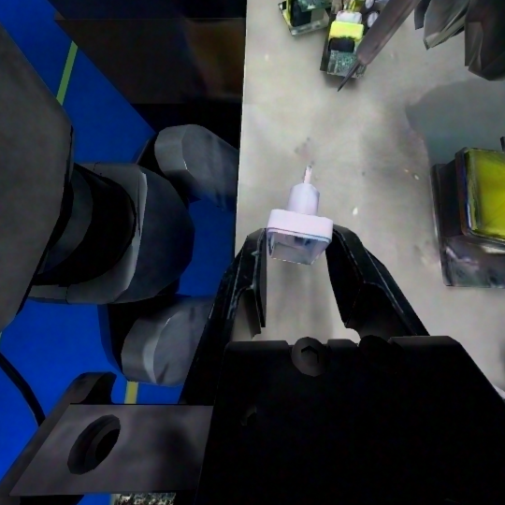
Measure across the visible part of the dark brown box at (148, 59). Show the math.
Actual size ≈ 23.0 cm
Edge pixels: (147, 103), (150, 18)
Apparent size = √((150 − 147)² + (103 − 18)²) = 85 px
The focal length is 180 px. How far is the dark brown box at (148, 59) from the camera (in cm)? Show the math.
Depth = focal length × actual size ÷ apparent size = 180 × 23.0 ÷ 85 = 48.7 cm
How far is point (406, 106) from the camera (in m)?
0.17
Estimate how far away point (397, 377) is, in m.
0.02
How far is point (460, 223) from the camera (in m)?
0.13
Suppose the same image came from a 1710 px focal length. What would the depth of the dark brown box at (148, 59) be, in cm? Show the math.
Depth = focal length × actual size ÷ apparent size = 1710 × 23.0 ÷ 85 = 462.7 cm
